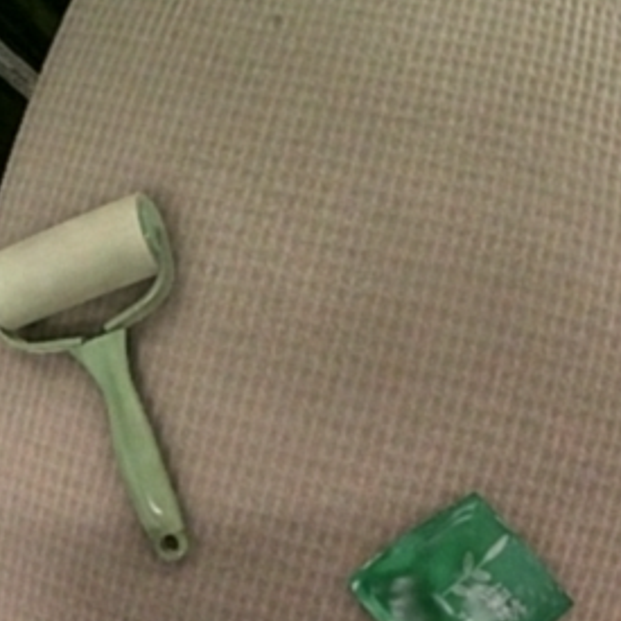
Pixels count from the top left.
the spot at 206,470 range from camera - 34.0 centimeters
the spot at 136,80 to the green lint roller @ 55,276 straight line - 13.7 centimeters
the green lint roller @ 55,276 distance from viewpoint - 32.1 centimeters
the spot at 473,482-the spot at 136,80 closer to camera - the spot at 473,482
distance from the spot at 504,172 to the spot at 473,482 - 16.8 centimeters
